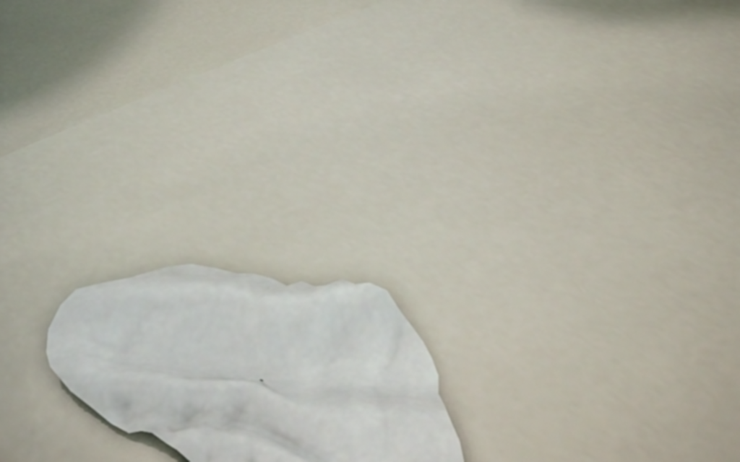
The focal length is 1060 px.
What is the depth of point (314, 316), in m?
0.253
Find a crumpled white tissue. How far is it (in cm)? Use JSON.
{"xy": [342, 406], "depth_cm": 23.3}
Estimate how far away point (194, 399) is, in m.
0.239
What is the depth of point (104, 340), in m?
0.252
